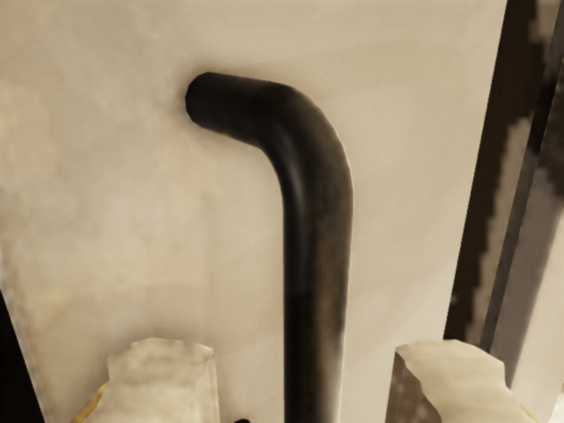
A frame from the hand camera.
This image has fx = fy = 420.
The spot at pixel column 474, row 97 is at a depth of 129 millimeters.
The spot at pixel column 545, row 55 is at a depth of 299 millimeters.
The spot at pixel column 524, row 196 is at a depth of 247 millimeters.
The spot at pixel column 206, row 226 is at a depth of 83 millimeters.
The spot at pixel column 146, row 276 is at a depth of 78 millimeters.
